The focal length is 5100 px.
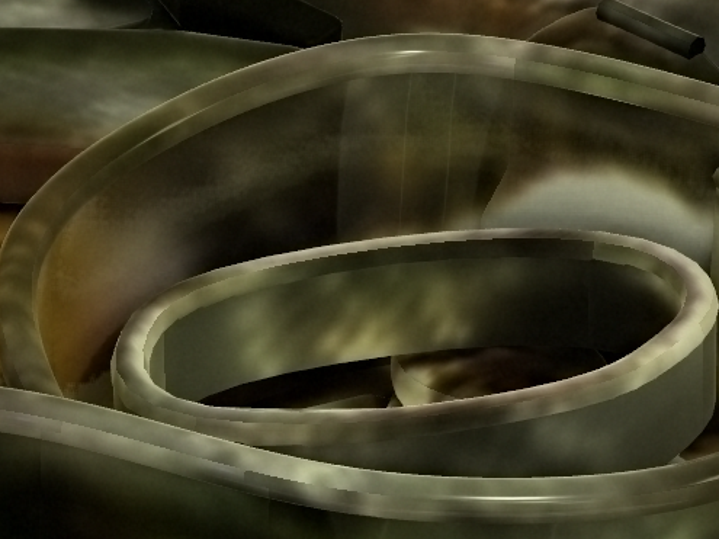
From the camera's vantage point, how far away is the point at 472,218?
65.2cm

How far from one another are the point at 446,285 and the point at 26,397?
0.09 meters

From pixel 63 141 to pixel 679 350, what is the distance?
4.34 inches

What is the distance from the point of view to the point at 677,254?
0.63 meters

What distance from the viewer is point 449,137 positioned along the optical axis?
0.65 m

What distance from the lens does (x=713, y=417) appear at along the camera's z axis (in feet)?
2.12

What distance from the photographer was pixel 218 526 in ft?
1.83

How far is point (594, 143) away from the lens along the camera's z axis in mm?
640

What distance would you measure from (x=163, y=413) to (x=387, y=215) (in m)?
0.07

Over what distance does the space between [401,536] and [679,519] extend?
0.103 ft

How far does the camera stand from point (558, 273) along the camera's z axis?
2.101 feet

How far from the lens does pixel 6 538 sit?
1.868ft

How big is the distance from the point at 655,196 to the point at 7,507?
111mm

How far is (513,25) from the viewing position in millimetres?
726

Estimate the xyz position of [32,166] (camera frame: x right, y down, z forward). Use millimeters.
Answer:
(-44, -14, 684)

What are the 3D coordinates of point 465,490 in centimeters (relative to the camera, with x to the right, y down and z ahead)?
(1.2, 2.4, 55.3)

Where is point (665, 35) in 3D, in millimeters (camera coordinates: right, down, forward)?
(43, -33, 711)
